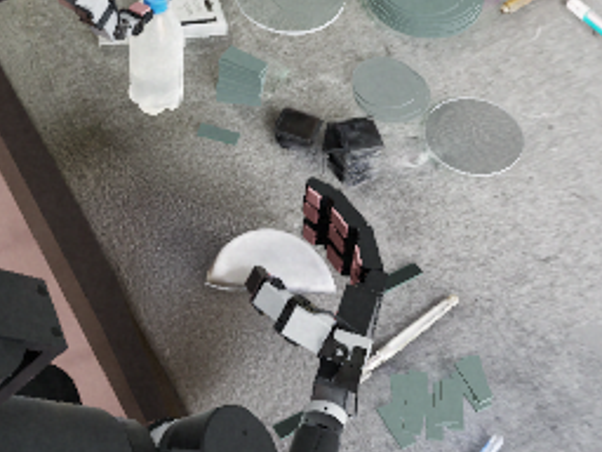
(1) Depth reading at the water bottle at <154, 88>?
(A) 335 cm (B) 108 cm (C) 191 cm (D) 590 cm
Solution: (C)
(2) I'd like to know the distance between the water bottle at <154, 88> and the small glass disc at <389, 74>.
(A) 22 cm (B) 38 cm (C) 68 cm (D) 12 cm
Solution: (B)
(3) the depth at the point at <262, 366>?
(A) 180 cm (B) 48 cm (C) 351 cm (D) 93 cm
Solution: (A)
